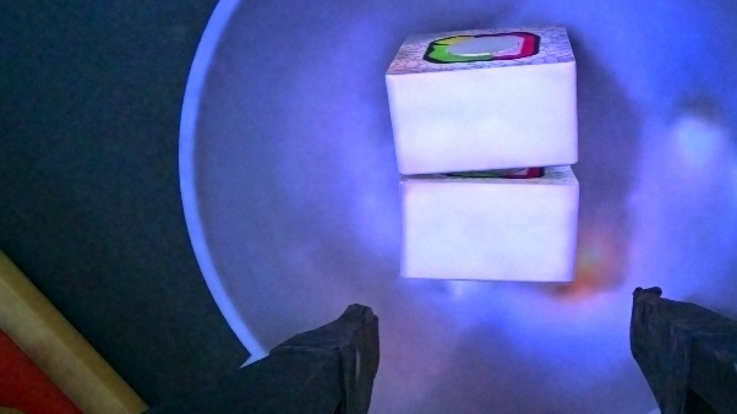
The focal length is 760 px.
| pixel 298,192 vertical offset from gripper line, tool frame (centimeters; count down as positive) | -0.8 |
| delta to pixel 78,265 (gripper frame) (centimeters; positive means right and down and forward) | [-11.5, 2.4, 5.8] |
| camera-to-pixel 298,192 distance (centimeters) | 18.1 |
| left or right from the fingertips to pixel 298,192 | left |
